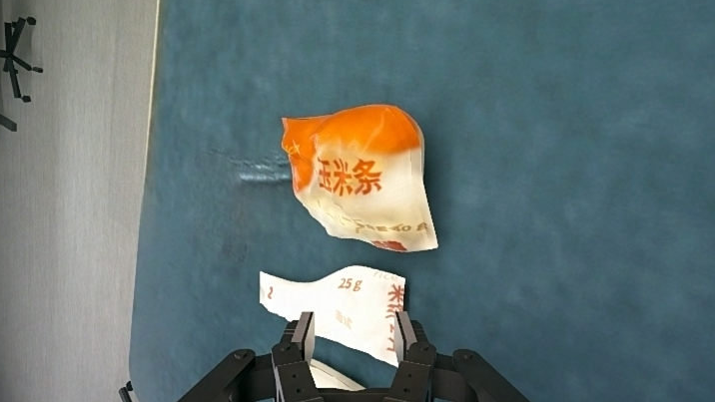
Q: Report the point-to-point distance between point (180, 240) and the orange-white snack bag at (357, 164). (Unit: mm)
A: 315 mm
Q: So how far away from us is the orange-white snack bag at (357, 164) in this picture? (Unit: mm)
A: 194 mm
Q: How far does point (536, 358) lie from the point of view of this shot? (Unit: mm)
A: 217 mm
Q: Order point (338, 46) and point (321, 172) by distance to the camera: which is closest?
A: point (321, 172)
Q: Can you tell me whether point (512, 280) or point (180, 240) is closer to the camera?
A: point (512, 280)
